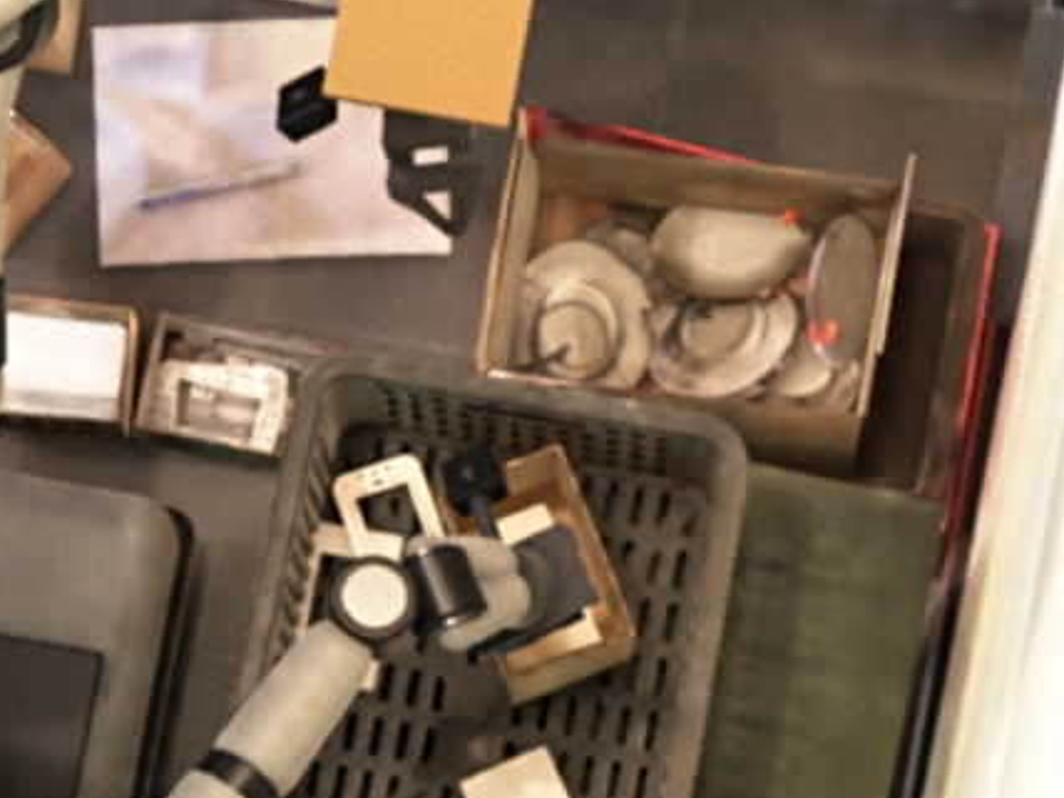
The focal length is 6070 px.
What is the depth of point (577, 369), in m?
4.876
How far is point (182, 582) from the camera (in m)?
5.050
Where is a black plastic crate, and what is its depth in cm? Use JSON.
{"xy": [595, 431], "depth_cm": 446.8}
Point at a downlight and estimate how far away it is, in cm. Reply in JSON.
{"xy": [712, 247], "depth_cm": 487.7}
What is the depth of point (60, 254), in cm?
518.2
